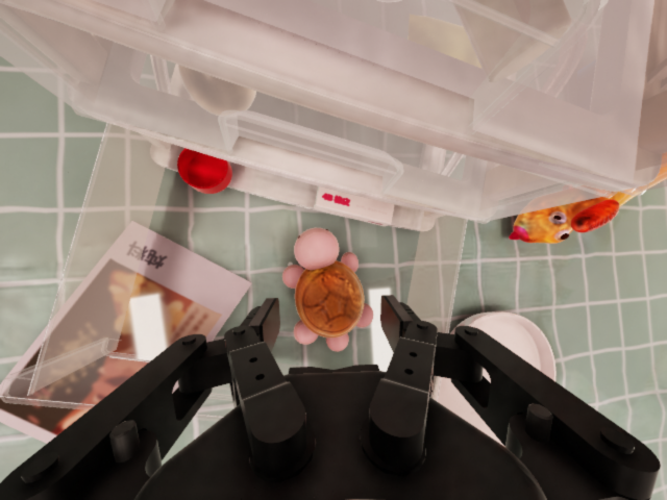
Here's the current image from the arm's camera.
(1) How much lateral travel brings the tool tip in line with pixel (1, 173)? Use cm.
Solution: left: 20.9
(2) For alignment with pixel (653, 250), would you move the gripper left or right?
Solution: right
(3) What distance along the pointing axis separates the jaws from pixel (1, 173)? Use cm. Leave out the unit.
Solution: 2.6
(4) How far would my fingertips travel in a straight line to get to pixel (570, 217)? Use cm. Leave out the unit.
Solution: 20.1
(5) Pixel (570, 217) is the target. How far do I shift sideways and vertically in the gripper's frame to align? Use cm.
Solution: right: 18.8, up: 5.6
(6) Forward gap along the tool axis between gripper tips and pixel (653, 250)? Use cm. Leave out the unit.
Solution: 9.3
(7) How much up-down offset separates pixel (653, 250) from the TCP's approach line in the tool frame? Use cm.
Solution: up: 1.9
